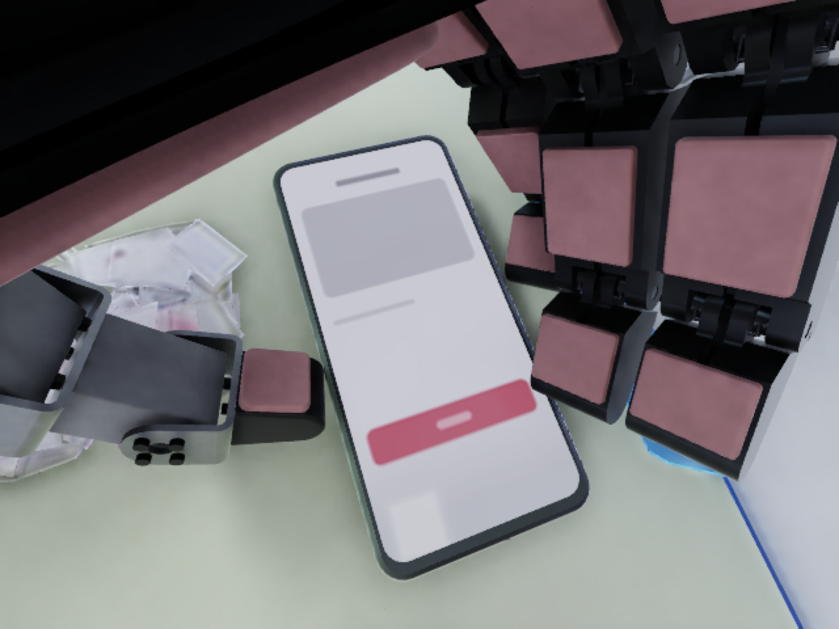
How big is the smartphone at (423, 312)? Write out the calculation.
Physical size ≈ 16.0 cm
Edges: (377, 144), (489, 547)
Size in pixels = sqrt((489 - 377)^2 + (547 - 144)^2) = 418 px
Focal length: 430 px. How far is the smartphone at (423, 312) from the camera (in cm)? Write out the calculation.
Depth = focal length * physical size / size in pixels = 430 * 16.0 / 418 = 16.5 cm
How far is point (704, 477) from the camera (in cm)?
18.2
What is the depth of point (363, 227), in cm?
17.2
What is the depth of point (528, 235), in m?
0.160
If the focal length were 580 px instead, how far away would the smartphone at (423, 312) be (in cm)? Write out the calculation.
Depth = focal length * physical size / size in pixels = 580 * 16.0 / 418 = 22.2 cm
